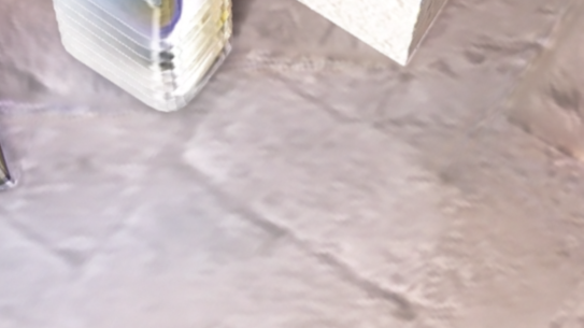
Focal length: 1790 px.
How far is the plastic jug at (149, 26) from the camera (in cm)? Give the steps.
True size ≈ 15.4 cm
Endpoints: (58, 25), (232, 27)
Apparent size = √((232 − 58)² + (27 − 25)²) = 174 px
Distance from the camera = focal length × true size / apparent size = 1790 × 15.4 / 174 = 158.4 cm
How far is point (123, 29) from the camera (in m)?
1.484
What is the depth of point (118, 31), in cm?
149.9
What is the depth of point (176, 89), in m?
1.576
